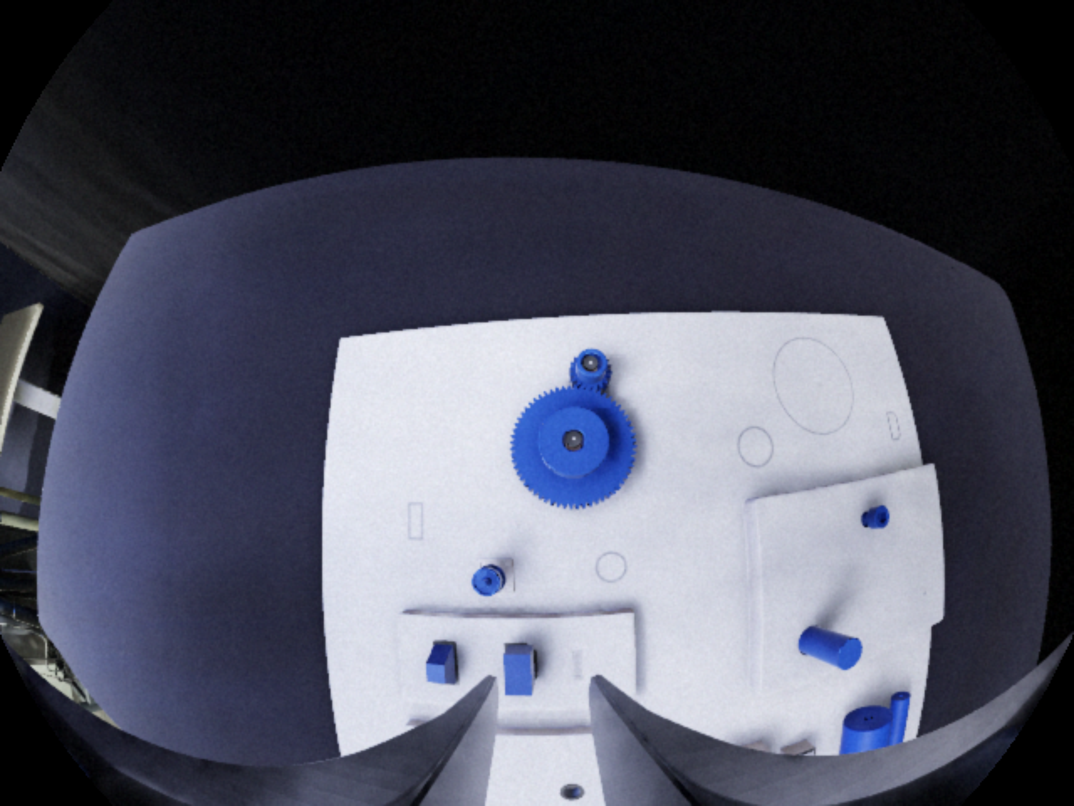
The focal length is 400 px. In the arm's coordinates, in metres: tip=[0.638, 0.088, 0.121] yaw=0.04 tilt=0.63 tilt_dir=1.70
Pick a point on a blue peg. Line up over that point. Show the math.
Blue peg: pixel (833, 654)
Spot straight below the gripper: (552, 626)
Error right in the picture ~ 0.127 m
Error up in the picture ~ -0.022 m
Picture right, in the arm's axes = (cos(yaw), sin(yaw)) = (cos(0.04), sin(0.04)) = (0.999, 0.040)
Picture up, in the arm's axes = (-sin(yaw), cos(yaw)) = (-0.040, 0.999)
Move = error right * picture right + error up * picture up = 0.127 * (0.999, 0.040) + (-0.022) * (-0.040, 0.999) = (0.128, -0.017) m
Goal = tip + move = (0.638, 0.088) + (0.128, -0.017) = (0.766, 0.071) m
Length of the move = sqrt(0.128**2 + (-0.017)**2) = 0.129 m
Lined up before the move (within 0.02 m)? 0.129 >= 0.02, so no
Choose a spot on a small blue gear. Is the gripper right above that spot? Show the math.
Small blue gear: pixel (601, 378)
Spot straight below the gripper: (552, 626)
Error right in the picture ~ 0.026 m
Error up in the picture ~ 0.121 m
Picture right, in the arm's axes = (cos(yaw), sin(yaw)) = (cos(0.04), sin(0.04)) = (0.999, 0.040)
Picture up, in the arm's axes = (-sin(yaw), cos(yaw)) = (-0.040, 0.999)
Move = error right * picture right + error up * picture up = 0.026 * (0.999, 0.040) + 0.121 * (-0.040, 0.999) = (0.021, 0.122) m
Goal = tip + move = (0.638, 0.088) + (0.021, 0.122) = (0.659, 0.210) m
Length of the move = sqrt(0.021**2 + 0.122**2) = 0.124 m
Lined up (within 0.02 m)? 0.124 >= 0.02, so no
